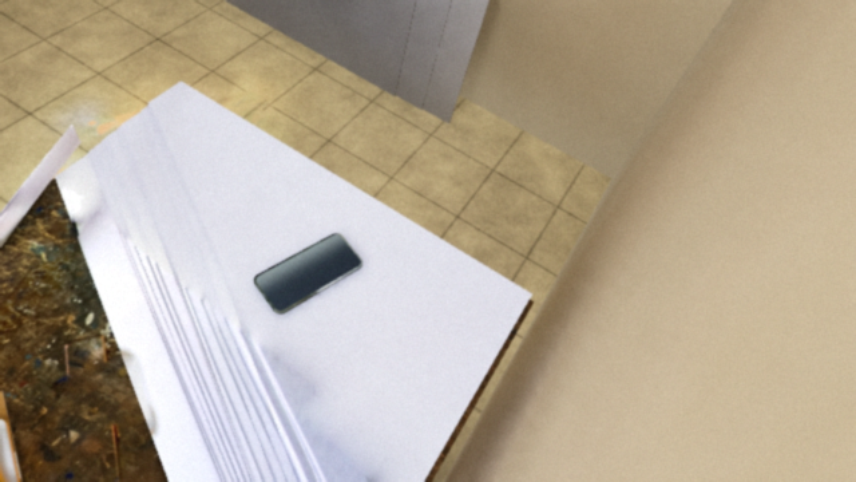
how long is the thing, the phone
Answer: around 16.8cm
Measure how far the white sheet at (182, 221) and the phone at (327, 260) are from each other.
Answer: around 25.6cm
